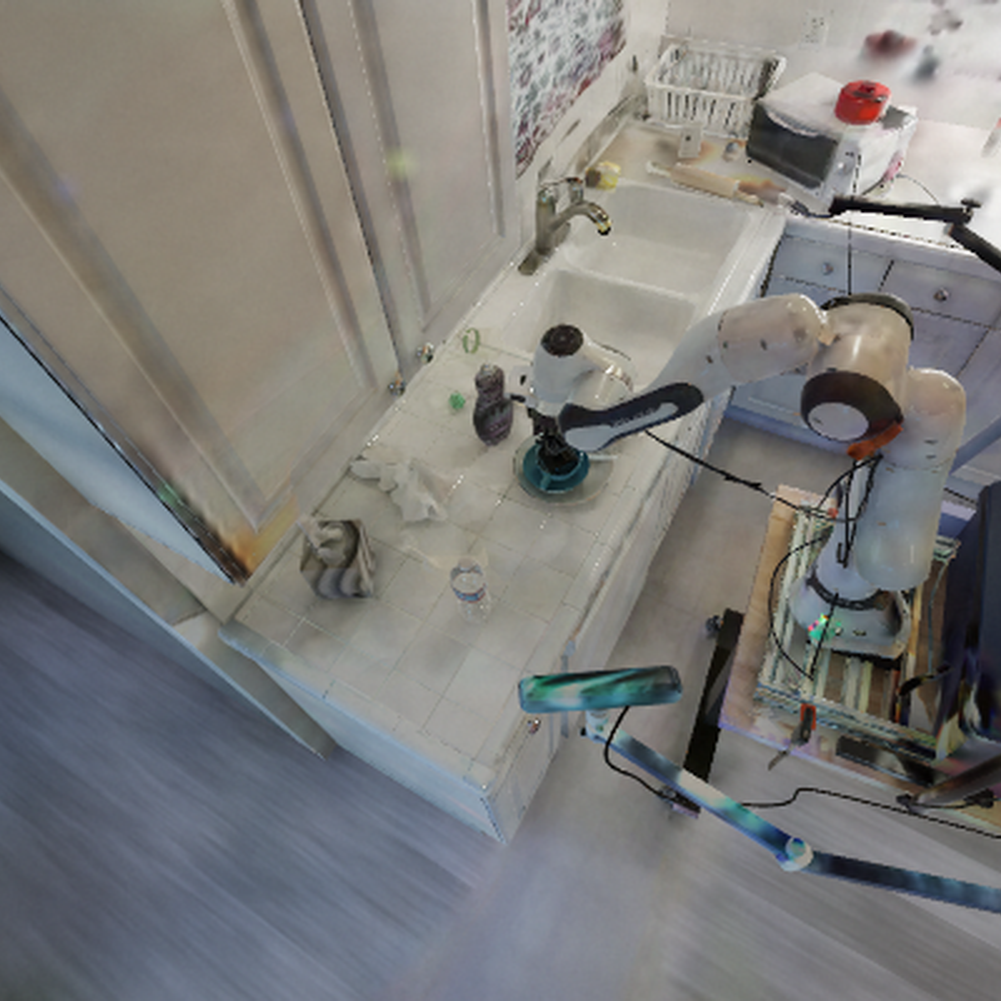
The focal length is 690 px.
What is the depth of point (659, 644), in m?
2.24
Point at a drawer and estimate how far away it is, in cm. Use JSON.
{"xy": [814, 264], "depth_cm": 203.2}
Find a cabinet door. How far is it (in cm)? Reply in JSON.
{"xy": [454, 236], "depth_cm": 102.4}
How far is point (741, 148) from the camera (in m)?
2.16
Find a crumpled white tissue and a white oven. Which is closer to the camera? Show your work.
Crumpled white tissue: pixel (376, 456), depth ≈ 159.3 cm
White oven: pixel (814, 146), depth ≈ 187.8 cm
Depths: 159.3 < 187.8
Closer: crumpled white tissue
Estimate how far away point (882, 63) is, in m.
2.09
